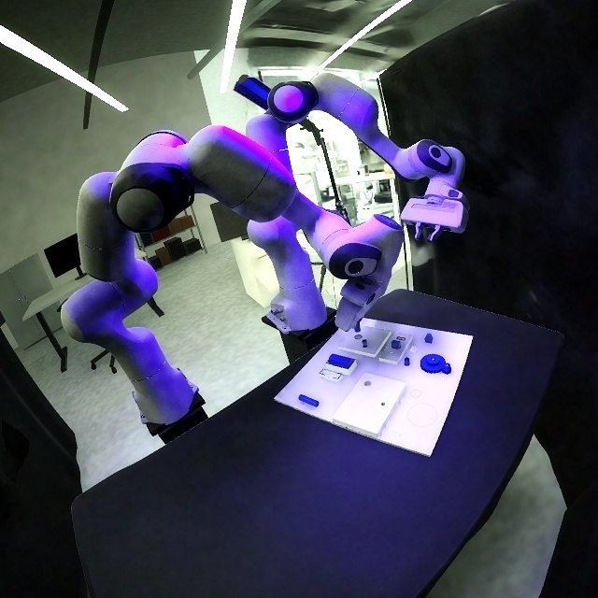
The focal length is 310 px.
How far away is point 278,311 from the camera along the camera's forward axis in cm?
94.6

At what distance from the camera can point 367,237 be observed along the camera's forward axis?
1.906ft

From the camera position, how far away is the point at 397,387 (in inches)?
24.79

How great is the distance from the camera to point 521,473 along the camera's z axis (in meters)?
0.916

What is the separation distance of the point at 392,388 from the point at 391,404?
4.7 centimetres

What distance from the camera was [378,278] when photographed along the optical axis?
2.128 feet

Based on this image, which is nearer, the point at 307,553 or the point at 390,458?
the point at 307,553

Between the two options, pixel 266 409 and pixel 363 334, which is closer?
pixel 266 409

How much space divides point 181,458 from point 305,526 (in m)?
0.325

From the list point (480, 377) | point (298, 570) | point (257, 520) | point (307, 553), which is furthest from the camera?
point (480, 377)

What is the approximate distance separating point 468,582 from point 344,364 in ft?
3.159

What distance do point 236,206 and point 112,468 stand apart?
181.1 centimetres

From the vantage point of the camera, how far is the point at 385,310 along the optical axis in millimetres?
946

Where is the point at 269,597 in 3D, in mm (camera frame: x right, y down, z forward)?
(-44, 450, 305)

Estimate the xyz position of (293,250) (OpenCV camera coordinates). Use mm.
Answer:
(-14, -130, 822)

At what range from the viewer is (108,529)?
1.384 ft

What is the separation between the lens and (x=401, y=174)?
81.7 cm
